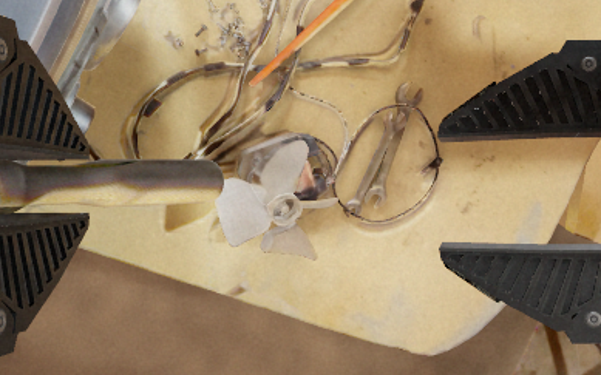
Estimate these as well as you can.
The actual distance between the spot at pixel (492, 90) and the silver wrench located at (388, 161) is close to 46 cm.
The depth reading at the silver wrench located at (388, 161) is 69 cm.
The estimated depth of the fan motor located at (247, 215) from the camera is 58 cm.
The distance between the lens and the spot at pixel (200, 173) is 24 cm.
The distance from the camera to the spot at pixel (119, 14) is 37 cm.
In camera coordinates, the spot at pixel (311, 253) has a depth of 61 cm.
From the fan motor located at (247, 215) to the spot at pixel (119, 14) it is 24 cm.
